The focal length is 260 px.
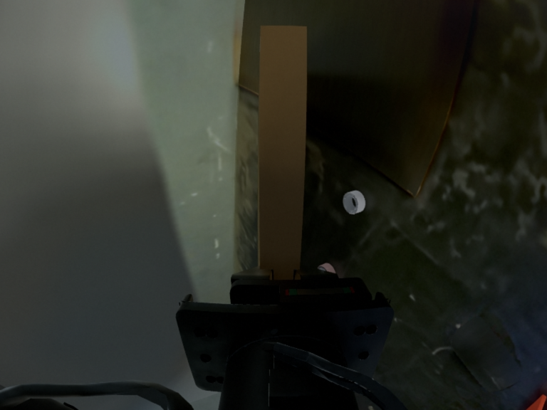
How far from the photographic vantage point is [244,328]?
0.106 metres

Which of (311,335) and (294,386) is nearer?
(294,386)

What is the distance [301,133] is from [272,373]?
0.102 m

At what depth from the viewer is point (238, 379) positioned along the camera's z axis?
3.14 inches

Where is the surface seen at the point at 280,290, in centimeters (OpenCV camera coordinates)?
(0.4, 4.1, 11.8)

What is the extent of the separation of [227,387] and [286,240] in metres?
0.084

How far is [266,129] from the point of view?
0.120 meters

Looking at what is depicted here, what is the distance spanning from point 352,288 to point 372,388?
6.9 cm

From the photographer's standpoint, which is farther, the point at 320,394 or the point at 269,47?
the point at 269,47

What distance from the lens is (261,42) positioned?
0.103 metres

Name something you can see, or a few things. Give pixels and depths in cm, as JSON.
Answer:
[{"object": "brown cardboard box", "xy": [276, 41], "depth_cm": 10.3}, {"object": "white tape roll", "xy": [354, 193], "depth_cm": 40.2}]

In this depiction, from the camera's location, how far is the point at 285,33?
0.333 ft

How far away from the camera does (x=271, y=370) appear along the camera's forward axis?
71mm

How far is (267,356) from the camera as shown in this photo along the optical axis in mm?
85

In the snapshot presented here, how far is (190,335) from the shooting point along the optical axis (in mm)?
108

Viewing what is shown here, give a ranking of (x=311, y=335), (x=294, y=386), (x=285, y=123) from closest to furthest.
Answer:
(x=294, y=386), (x=311, y=335), (x=285, y=123)

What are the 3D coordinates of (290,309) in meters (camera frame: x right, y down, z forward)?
(0.007, 0.046, 0.106)
